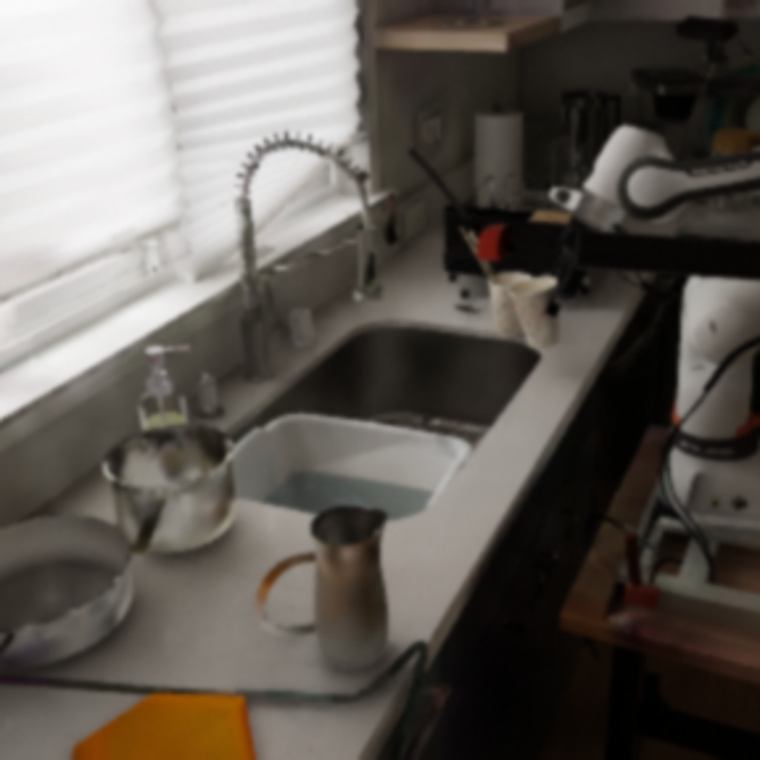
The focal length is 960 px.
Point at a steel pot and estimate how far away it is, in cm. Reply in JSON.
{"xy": [157, 500], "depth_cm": 121.6}
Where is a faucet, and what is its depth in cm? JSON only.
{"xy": [254, 323], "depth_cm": 168.3}
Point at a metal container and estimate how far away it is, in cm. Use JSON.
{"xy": [349, 610], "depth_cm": 102.5}
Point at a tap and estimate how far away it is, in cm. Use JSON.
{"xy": [370, 286], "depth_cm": 160.8}
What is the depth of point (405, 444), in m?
1.63
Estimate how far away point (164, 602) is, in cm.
117.4
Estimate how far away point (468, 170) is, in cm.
281.6
